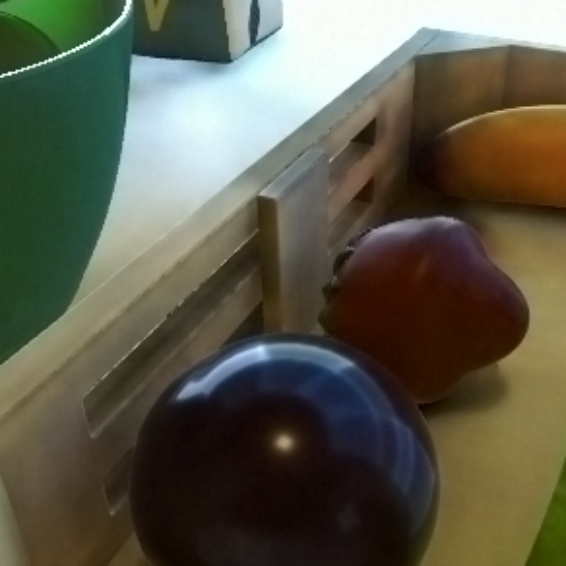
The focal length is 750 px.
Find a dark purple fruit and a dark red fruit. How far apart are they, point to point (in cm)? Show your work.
Dark purple fruit: pixel (291, 491), depth ~ 10.8 cm
Dark red fruit: pixel (435, 274), depth ~ 16.7 cm
Gap across the image ~ 4.4 cm
Depth gap = 16.7 - 10.8 = 5.9 cm
Total distance = sqrt(gap across the image**2 + depth gap**2) = sqrt(4.4**2 + 5.9**2) = 7.4 cm
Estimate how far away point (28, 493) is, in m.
0.119
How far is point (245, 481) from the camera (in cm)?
10.8
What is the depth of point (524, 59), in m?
0.278
